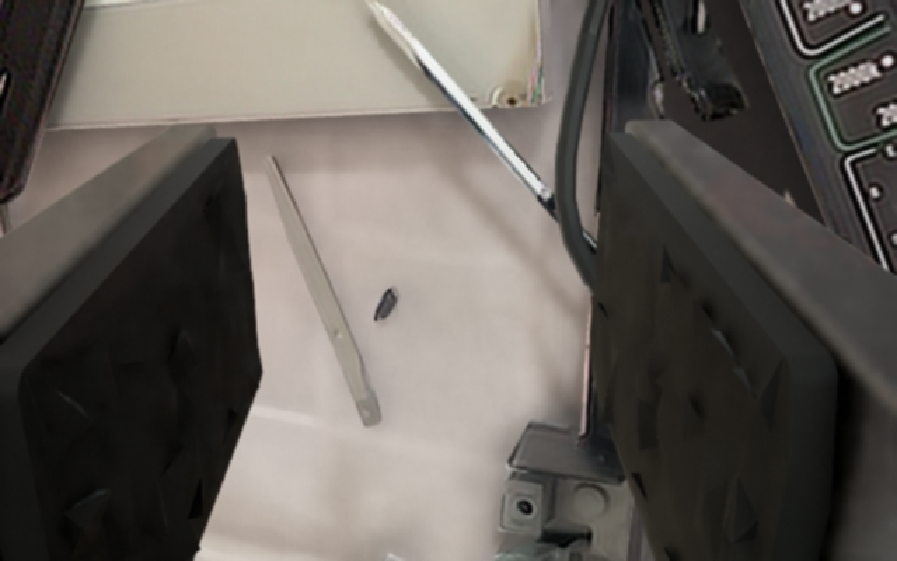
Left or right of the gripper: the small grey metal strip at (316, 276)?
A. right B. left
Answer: B.
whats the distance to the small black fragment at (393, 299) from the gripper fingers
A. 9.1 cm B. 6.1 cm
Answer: A.
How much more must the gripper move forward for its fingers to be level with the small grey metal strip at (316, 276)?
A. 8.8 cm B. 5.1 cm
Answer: A.
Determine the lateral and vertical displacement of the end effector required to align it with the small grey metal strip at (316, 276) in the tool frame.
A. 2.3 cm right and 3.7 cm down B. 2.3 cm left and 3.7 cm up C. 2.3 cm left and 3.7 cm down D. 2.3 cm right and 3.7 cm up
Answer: C.
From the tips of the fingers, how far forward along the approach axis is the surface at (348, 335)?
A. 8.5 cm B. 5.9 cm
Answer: A.
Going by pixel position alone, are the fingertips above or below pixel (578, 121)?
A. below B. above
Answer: A.
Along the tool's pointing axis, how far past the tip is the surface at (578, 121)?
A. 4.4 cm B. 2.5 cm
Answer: A.
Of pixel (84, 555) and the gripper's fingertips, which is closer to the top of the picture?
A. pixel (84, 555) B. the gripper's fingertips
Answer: B.
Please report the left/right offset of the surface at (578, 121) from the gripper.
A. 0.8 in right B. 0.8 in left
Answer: A.
